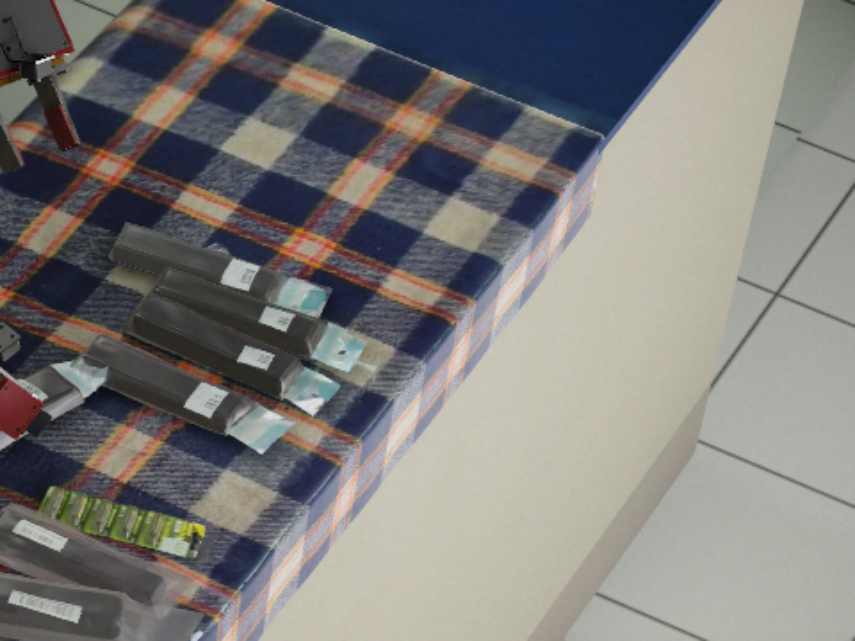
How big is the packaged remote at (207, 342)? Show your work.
Actual size ≈ 21.0 cm
Edge pixels: (133, 310), (331, 397)
Size in pixels = √((331 − 133)² + (397 − 310)²) = 216 px
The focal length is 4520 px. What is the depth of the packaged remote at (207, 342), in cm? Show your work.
Distance from the camera = focal length × actual size ÷ size in pixels = 4520 × 21.0 ÷ 216 = 439.4 cm
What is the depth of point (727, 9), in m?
5.066
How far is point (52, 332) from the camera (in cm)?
435.7
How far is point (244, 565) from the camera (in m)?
4.139
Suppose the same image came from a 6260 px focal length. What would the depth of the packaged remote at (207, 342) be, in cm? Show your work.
Distance from the camera = focal length × actual size ÷ size in pixels = 6260 × 21.0 ÷ 216 = 608.6 cm
